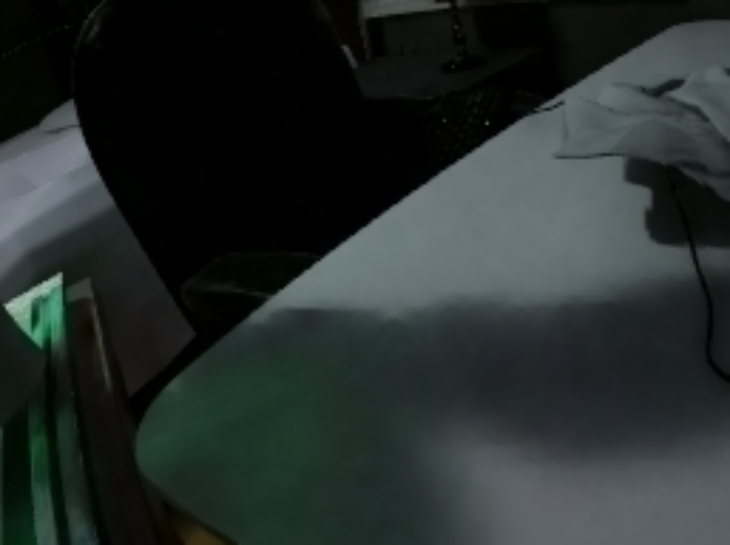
Question: Can you tell how far the surface at column 512, row 302 is from the camera, in m?
Answer: About 0.461 metres

Question: Can you tell how far the surface at column 725, row 407 is from the camera, in m?
Answer: About 0.314 metres

Question: Can you tell how far the black office chair seen at column 254, row 200 is from the camera, in m?
Answer: About 1.049 metres

